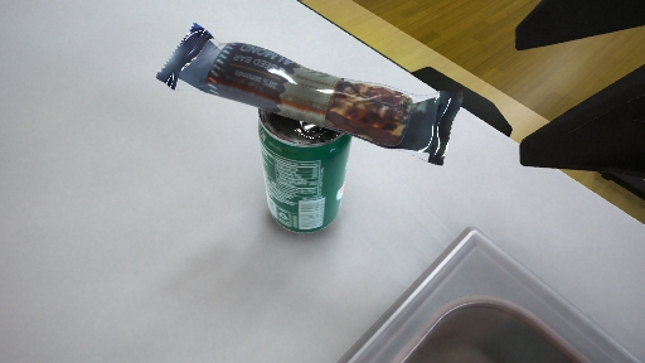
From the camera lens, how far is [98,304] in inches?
9.34

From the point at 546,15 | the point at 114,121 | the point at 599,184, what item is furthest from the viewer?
the point at 599,184

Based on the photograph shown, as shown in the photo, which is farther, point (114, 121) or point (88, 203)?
point (114, 121)

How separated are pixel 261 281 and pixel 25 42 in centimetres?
38.5

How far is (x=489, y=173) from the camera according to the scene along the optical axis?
1.043 feet

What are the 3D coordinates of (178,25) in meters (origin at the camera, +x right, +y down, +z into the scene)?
(-0.170, -0.184, 0.424)

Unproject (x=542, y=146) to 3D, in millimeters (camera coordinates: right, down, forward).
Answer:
(77, -12, 126)

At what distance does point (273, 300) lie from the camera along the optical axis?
0.244 metres

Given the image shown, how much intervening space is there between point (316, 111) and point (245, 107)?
0.187 m

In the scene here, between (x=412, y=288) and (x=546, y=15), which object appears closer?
(x=546, y=15)

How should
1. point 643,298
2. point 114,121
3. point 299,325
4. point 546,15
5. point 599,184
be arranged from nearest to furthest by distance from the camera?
point 546,15, point 299,325, point 643,298, point 114,121, point 599,184

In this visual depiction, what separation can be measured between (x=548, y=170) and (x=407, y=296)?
18.6cm

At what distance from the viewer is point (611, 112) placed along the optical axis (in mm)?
107

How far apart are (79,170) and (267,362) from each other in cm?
22.0

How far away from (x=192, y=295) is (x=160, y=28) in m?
0.326

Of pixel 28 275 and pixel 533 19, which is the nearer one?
pixel 533 19

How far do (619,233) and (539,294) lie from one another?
0.099m

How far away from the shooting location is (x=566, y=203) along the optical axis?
11.94 inches

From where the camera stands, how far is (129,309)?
0.236 metres

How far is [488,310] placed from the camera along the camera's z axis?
25.6 centimetres

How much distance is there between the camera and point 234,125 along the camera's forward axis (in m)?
0.336

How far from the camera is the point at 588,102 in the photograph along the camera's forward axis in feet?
0.358

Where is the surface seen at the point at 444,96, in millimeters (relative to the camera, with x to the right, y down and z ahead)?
(65, -46, 193)
